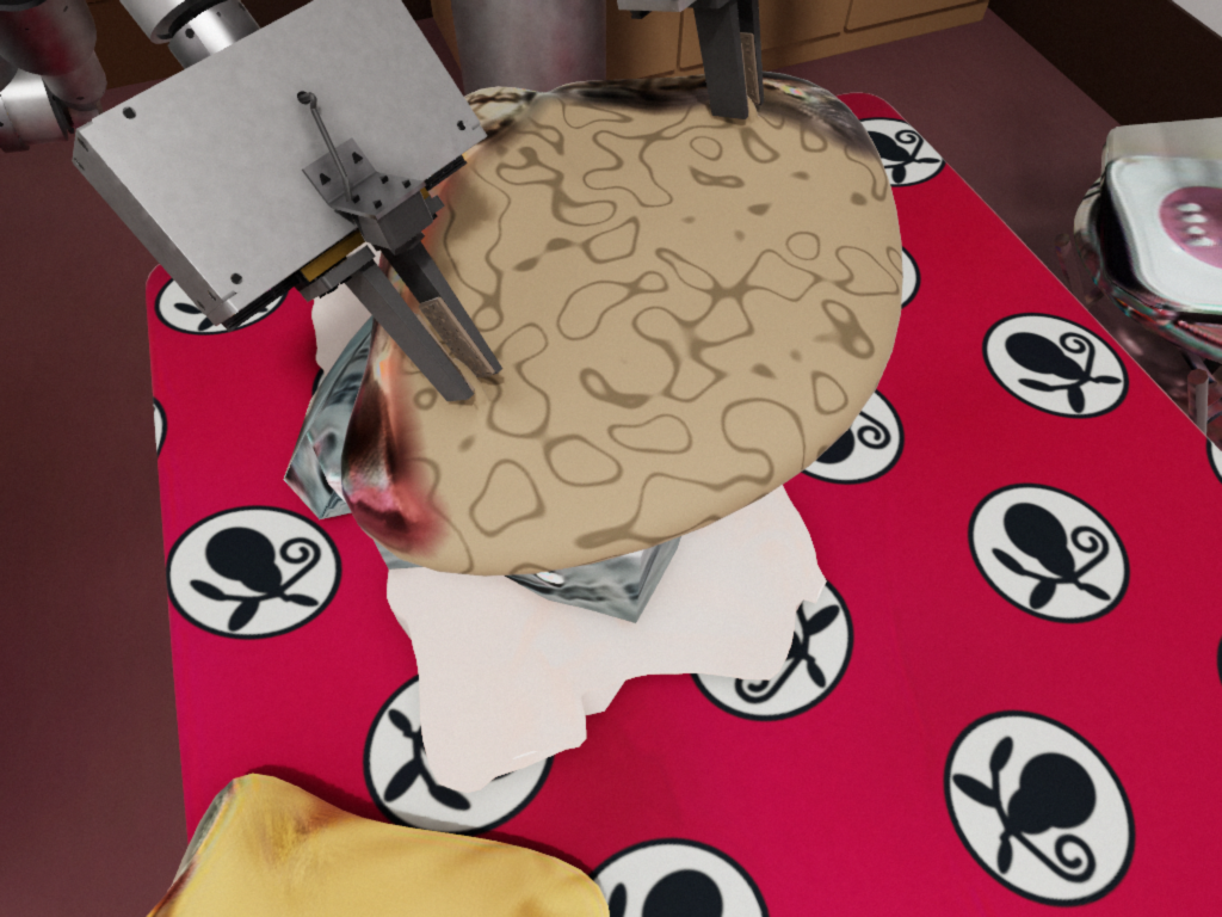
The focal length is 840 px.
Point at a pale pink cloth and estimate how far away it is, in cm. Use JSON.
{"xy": [543, 660], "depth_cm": 56.0}
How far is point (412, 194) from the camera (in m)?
0.344
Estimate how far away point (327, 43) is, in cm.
35.6
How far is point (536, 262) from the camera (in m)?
0.497
